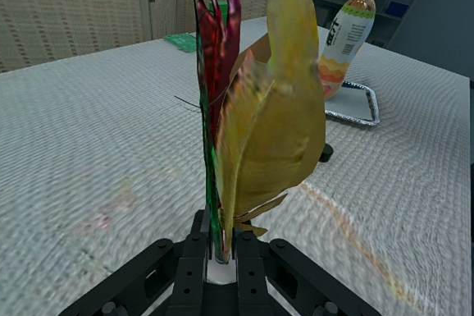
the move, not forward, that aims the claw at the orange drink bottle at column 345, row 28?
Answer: 21.8 centimeters to the right, 17.6 centimeters up.
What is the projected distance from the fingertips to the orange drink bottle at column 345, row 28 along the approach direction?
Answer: 32.8 centimeters.
